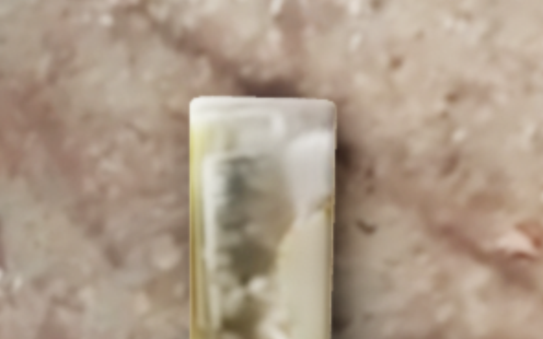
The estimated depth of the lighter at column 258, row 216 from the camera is 12.5 centimeters.
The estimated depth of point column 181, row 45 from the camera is 13.5 centimeters.
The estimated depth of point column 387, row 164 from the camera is 13.8 centimeters.
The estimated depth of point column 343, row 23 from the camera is 13.6 centimeters.
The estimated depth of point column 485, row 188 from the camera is 13.9 centimeters.
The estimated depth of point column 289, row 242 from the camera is 12.5 centimeters.
